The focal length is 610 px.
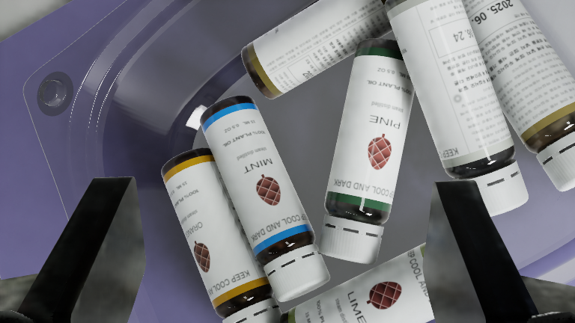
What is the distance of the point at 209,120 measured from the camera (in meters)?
0.234

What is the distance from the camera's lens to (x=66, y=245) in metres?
0.093

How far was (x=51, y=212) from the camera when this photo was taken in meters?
0.290

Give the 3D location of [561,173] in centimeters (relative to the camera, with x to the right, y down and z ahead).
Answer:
(8.5, 0.4, 18.9)

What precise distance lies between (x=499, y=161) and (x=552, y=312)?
12.1 centimetres

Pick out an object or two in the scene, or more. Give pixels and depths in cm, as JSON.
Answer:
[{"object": "bottle", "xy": [489, 146], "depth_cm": 19.1}]

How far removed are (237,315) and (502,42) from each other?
5.09 inches

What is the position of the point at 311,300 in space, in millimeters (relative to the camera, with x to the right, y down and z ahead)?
(8, 49, 216)

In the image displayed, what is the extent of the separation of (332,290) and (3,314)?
0.489ft

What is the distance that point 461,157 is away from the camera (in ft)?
0.637

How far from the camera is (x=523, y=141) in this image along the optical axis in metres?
0.199

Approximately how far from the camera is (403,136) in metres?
0.215

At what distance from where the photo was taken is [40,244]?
28.9cm

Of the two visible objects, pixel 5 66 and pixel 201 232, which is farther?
pixel 5 66

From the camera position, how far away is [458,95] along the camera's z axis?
19.1 cm

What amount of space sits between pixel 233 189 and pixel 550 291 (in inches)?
5.92

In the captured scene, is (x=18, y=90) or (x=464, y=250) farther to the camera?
(x=18, y=90)

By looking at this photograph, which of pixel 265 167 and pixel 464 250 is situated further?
pixel 265 167
